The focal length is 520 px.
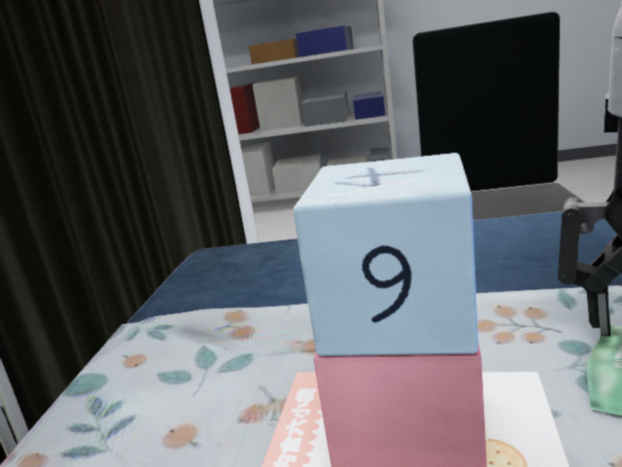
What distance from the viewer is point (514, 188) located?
1.623m

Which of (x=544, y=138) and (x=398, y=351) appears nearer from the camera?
(x=398, y=351)

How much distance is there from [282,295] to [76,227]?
15.37 inches

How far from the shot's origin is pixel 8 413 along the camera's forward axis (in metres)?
0.685

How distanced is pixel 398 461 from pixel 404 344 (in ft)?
0.209

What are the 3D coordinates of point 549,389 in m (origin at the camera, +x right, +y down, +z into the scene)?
(0.163, 0.106, 0.352)

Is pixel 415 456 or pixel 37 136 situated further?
pixel 37 136

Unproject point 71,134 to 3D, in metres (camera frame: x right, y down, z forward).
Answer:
(-0.349, -0.144, 0.752)

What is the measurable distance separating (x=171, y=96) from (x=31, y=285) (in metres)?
0.403

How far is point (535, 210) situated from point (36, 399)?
124.5 cm

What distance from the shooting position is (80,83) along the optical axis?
76.1 cm

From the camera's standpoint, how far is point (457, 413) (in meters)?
0.223

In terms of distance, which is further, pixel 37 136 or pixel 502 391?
pixel 37 136

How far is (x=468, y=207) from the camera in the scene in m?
0.190

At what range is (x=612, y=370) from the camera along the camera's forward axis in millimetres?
351

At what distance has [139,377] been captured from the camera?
0.439m

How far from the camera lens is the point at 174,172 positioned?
3.071 ft

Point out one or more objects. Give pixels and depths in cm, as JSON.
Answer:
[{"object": "blue cube block", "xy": [373, 217], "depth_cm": 19.8}]
